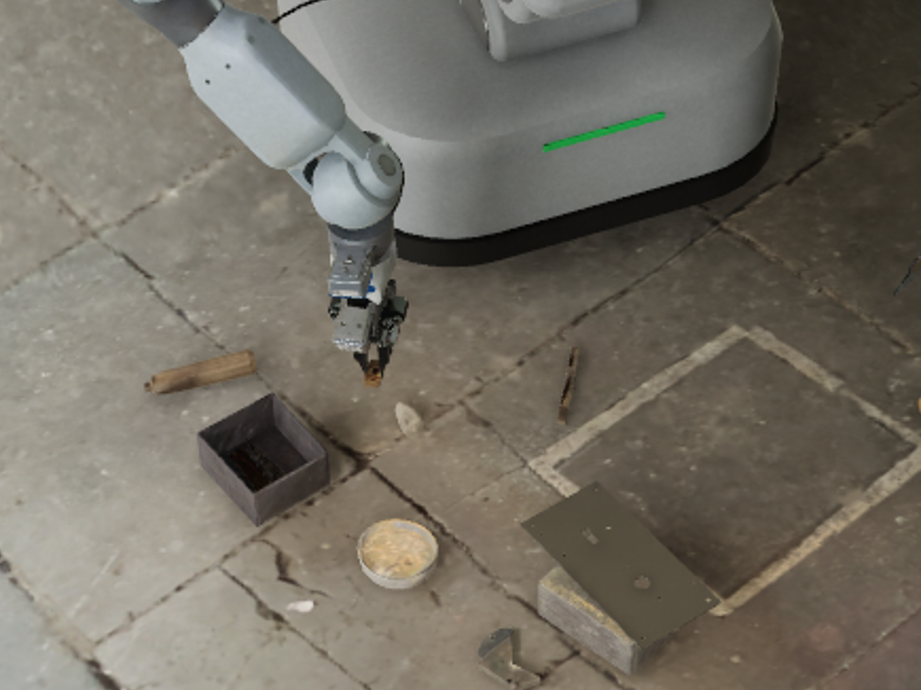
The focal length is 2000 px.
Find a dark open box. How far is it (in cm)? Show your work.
Location: (289, 451)
Edge pixels: (218, 485), (311, 431)
Span in pixels = √((311 − 218)² + (485 − 431)²) = 108 px
Real span ≈ 13.3 cm
Depth = focal length × real span ÷ span in pixels = 2000 × 13.3 ÷ 108 = 246.3 cm
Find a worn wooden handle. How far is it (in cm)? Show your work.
Location: (204, 371)
Edge pixels: (144, 388), (255, 360)
Span in pixels = √((255 − 144)² + (388 − 360)²) = 114 px
Real span ≈ 14.9 cm
Depth = focal length × real span ÷ span in pixels = 2000 × 14.9 ÷ 114 = 261.4 cm
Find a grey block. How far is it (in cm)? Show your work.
Location: (589, 616)
Edge pixels: (537, 589), (652, 653)
Span in pixels = √((652 − 537)² + (653 − 589)²) = 132 px
Real span ≈ 14.6 cm
Depth = focal length × real span ÷ span in pixels = 2000 × 14.6 ÷ 132 = 221.2 cm
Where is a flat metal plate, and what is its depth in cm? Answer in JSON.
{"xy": [589, 559], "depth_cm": 226.5}
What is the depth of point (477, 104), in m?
2.476
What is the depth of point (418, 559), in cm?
236.1
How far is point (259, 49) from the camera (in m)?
2.112
